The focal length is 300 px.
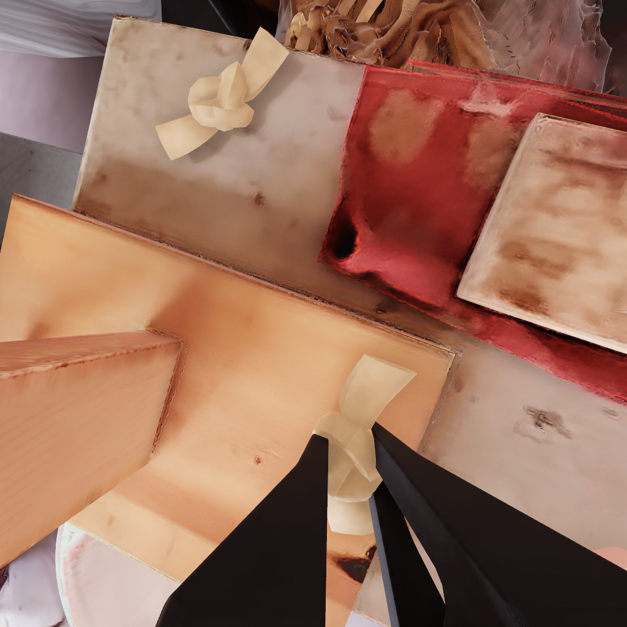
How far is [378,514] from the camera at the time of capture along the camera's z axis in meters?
0.085

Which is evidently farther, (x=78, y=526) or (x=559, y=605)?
(x=78, y=526)

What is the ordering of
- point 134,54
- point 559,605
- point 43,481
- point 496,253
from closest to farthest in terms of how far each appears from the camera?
point 559,605 → point 43,481 → point 496,253 → point 134,54

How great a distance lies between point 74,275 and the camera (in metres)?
0.138

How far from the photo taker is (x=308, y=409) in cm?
12.2

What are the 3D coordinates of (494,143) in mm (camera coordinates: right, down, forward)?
(74, -70, 124)

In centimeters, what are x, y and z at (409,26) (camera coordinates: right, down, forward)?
(10.2, -30.4, 31.9)

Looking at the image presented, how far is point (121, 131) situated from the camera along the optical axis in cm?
16.0

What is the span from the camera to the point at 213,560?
0.137ft

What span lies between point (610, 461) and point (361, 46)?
1.355 ft

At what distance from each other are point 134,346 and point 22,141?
53.7cm

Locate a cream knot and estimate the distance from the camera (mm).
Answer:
(215, 98), 130 mm

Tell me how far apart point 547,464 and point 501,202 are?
0.366ft

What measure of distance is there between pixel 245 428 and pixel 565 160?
16.0 cm

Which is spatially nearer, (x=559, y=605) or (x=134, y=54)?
(x=559, y=605)

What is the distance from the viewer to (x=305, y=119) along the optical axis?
0.142 metres

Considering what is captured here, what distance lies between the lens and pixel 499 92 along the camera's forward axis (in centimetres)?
12.3

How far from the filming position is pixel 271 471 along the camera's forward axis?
126 mm
